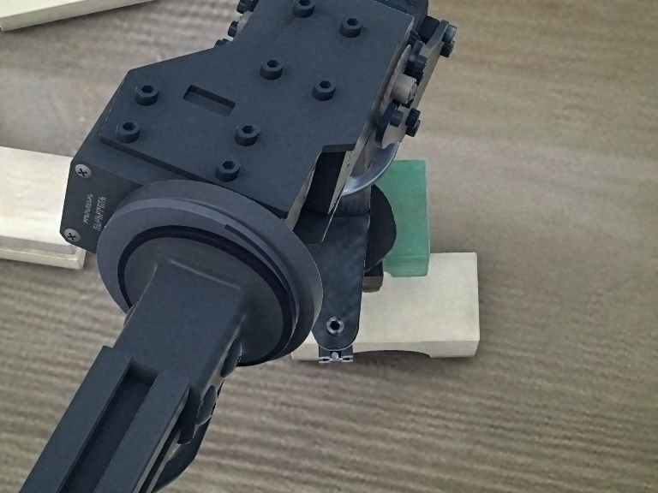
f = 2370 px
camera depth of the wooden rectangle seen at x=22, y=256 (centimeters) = 79.3
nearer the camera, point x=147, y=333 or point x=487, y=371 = point x=147, y=333
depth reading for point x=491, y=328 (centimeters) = 79.8
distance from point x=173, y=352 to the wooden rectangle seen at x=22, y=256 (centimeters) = 31.5
